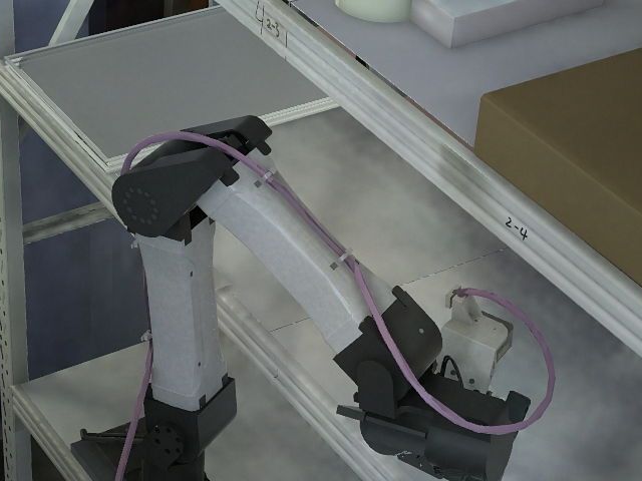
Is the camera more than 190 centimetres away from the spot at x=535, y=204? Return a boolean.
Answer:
False
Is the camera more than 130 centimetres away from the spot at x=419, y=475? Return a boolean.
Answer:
True
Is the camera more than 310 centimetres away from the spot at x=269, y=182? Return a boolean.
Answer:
False
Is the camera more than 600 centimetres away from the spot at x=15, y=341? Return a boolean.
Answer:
False
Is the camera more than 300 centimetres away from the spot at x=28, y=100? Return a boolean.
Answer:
False
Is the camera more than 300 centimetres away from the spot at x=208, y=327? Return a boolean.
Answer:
False
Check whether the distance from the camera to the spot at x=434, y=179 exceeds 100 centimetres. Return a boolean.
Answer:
True
